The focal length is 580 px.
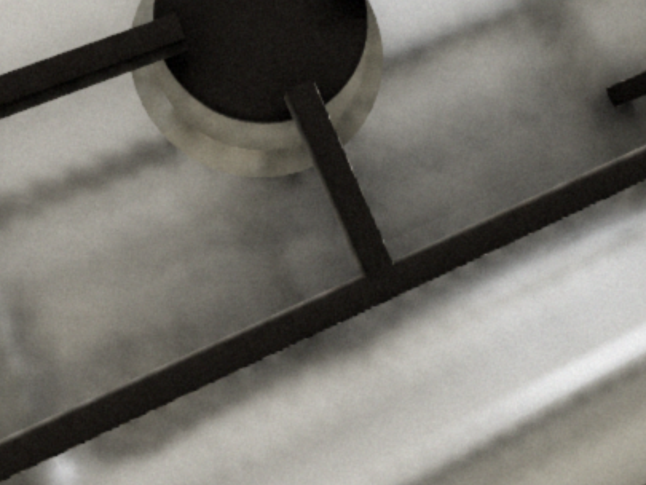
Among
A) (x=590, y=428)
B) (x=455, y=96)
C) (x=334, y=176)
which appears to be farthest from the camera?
(x=455, y=96)

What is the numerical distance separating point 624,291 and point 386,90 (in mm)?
101

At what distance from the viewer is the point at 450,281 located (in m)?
0.193

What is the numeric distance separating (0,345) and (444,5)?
0.583ft

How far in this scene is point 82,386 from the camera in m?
0.177

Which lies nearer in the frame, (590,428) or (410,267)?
(410,267)

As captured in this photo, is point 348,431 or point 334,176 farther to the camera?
point 348,431

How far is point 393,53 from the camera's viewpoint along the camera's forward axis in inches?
7.55

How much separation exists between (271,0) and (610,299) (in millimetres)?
139

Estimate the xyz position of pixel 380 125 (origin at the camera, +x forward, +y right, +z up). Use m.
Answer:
(0.191, 0.019, 0.039)

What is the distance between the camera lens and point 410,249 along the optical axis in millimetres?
192

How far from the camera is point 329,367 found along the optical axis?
0.185 metres

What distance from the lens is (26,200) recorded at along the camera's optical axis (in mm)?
175

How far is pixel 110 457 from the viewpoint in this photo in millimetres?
176

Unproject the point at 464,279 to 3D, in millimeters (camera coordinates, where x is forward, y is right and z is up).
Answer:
(193, 47, -12)

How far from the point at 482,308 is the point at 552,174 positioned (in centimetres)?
5.3

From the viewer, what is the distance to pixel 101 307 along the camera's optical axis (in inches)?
7.01

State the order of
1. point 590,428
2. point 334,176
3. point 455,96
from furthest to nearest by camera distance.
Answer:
point 455,96, point 590,428, point 334,176

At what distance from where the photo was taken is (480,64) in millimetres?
196

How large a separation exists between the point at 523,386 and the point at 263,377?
0.078m

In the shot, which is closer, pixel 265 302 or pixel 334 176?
pixel 334 176

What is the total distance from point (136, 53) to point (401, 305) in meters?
0.111

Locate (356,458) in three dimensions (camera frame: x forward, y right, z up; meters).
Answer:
(0.171, 0.010, -0.061)
